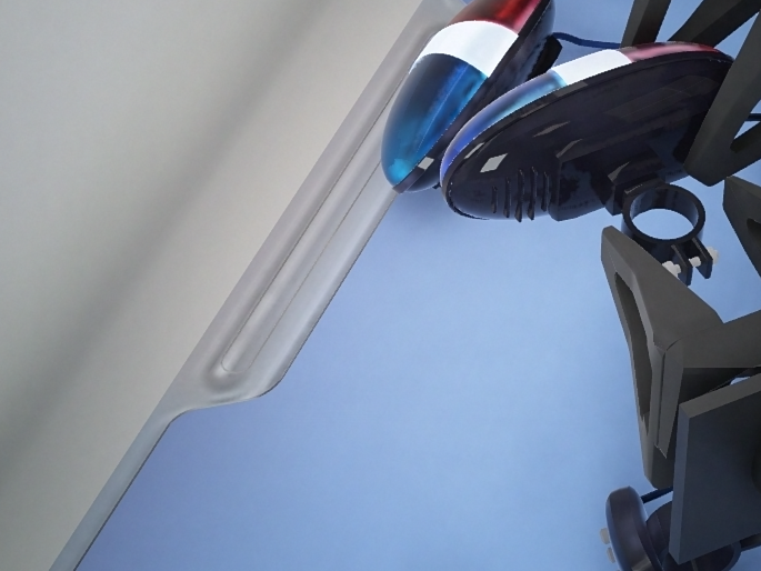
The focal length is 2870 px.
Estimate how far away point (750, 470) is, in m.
0.832
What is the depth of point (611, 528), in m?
0.929
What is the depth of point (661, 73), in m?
0.916
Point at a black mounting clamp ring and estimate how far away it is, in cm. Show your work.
Pixel: (660, 196)
Endpoints: (628, 188), (717, 262)
Size in the image = sqrt((717 - 628)**2 + (262 - 188)**2) = 116 px
Actual size ~ 3.8 cm
Distance from the camera = focal length * actual size / size in the image = 2870 * 3.8 / 116 = 94.0 cm
